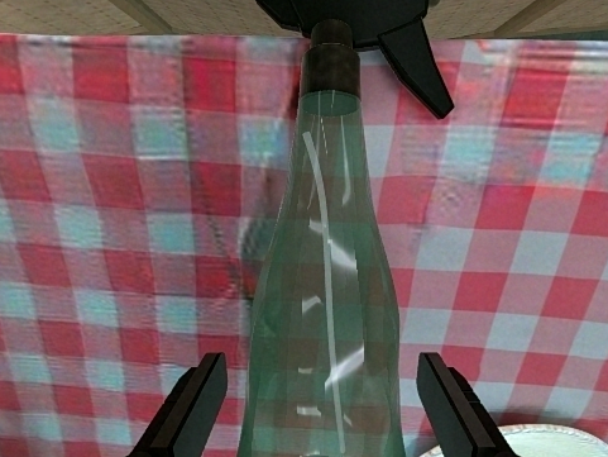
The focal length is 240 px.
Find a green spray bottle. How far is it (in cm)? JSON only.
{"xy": [344, 282], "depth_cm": 9.9}
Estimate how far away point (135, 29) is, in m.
0.699
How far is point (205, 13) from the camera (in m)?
0.574
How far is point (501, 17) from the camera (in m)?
0.613
